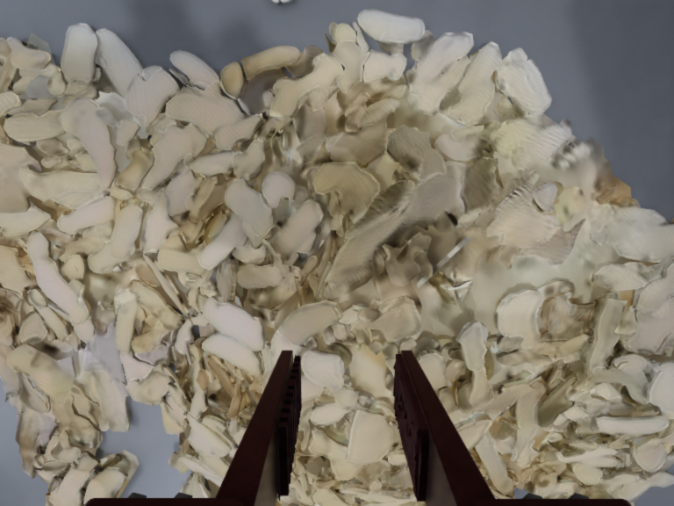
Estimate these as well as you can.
What lateral and vertical jog brings the TCP onto the line toward the mushroom slice @ 419,256?
=> Right: 1.5 inches and up: 1.2 inches
Where along the depth axis is the mushroom slice @ 419,256, counting from the camera?
=> 8.0 inches
Would you say point 2,89 is left or right of the gripper?
=> Left
Is point 620,252 on the left or right of the gripper as seen in the photo?
=> Right
how much sideways and how much vertical for the gripper to target point 384,400
=> Right: 1.0 inches and down: 2.3 inches
